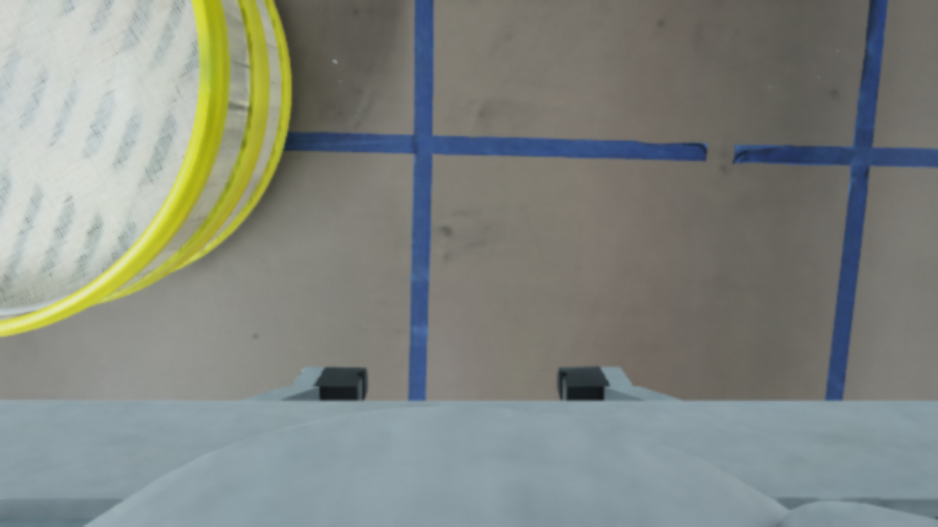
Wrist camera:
Operator: Point (387, 264), left of the hand or right of it?
Robot: left
Operator: Point (142, 8), left of the hand or right of it?
Robot: left
Operator: Point (195, 267), left of the hand or right of it?
Robot: left
Operator: How far must the jaws travel forward to reach the level of point (195, 267) in cm? No need to be exact.
Robot: 24
Operator: Please estimate how far point (142, 8) lies ahead of the gripper tips along its pointing axis. (Unit: cm) No need to be exact.
Robot: 16
Operator: Where does point (142, 8) lie vertically with respect to the gripper's line of approach, according to the wrist camera in cm? No need to be exact. Use signs: + is up.
Robot: +11
